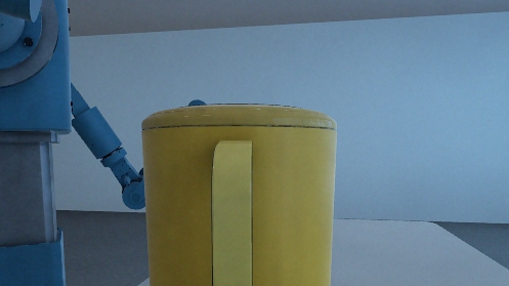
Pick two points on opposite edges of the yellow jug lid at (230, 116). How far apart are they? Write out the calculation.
Physical size ≈ 12.0 cm
Opposite edges: (148, 116), (329, 116)
Size in pixels = 329 − 148 = 181 px
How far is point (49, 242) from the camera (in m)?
0.60
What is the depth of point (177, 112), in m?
0.23
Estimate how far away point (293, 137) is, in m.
0.23
